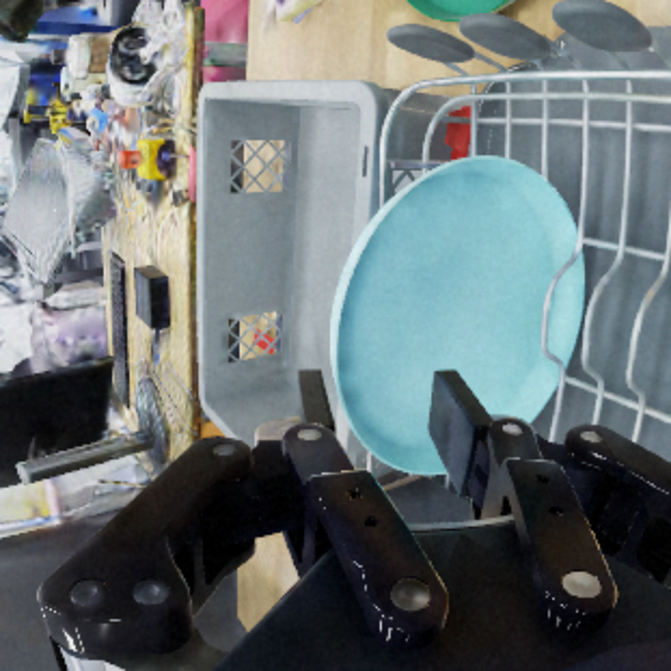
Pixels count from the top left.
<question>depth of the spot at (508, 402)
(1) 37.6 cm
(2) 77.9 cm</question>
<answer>1</answer>
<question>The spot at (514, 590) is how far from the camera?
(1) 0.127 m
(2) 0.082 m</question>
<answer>2</answer>
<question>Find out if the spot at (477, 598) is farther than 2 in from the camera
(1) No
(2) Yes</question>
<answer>2</answer>
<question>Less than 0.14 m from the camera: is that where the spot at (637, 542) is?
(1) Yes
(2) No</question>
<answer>1</answer>
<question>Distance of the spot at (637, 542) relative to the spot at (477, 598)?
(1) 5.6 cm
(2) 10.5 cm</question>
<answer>1</answer>
